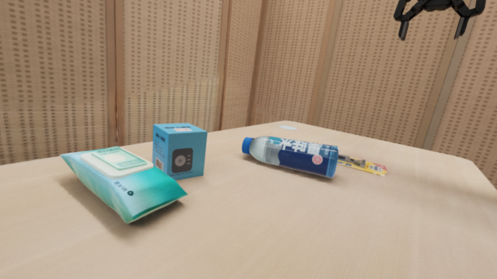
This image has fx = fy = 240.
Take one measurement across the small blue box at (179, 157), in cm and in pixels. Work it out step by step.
Physical size: about 10.3 cm
Opposite edges: (179, 123), (179, 179)
Size in the image = 179 - 123 = 56 px
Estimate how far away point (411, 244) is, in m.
0.299
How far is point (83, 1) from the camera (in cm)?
86.7
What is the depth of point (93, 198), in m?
0.317
